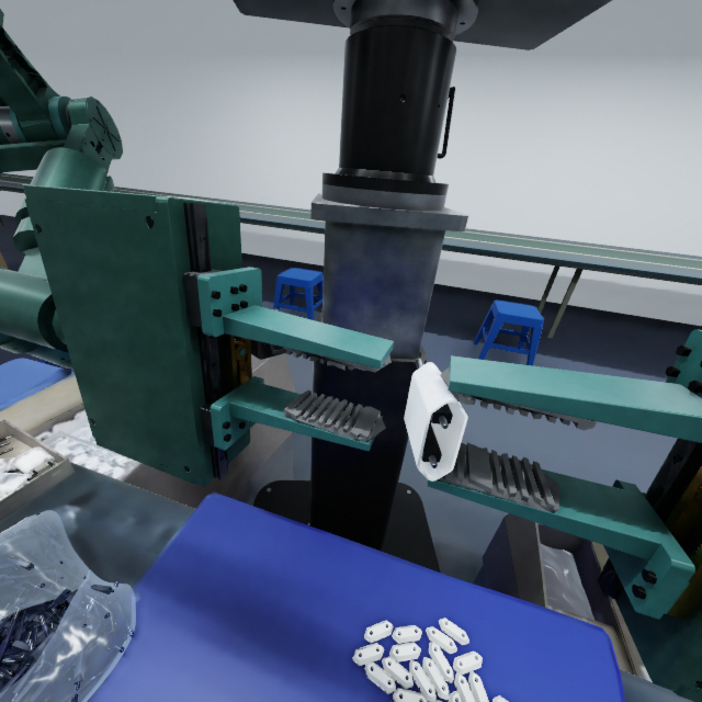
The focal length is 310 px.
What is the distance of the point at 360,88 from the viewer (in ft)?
0.88

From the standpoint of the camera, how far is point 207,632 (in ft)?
1.06

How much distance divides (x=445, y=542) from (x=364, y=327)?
115.5cm

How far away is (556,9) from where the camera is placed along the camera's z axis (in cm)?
26.5

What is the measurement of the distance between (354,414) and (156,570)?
0.39 meters

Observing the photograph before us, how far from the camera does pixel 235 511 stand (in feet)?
1.43

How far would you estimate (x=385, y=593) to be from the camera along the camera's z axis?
0.36m

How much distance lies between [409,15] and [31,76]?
0.41 metres

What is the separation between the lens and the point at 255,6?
0.998 feet

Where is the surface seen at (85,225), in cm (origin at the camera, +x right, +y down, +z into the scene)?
(-11.9, -5.6, 13.8)

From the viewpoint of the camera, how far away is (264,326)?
137 mm

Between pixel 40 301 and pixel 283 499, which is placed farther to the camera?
pixel 283 499

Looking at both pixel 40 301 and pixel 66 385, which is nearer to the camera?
pixel 40 301

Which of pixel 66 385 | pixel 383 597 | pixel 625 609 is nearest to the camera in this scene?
pixel 625 609

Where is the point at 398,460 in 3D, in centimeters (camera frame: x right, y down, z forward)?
(7.0, 16.1, 45.5)

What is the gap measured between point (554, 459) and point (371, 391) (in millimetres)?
1632

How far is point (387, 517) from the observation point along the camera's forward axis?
0.53m
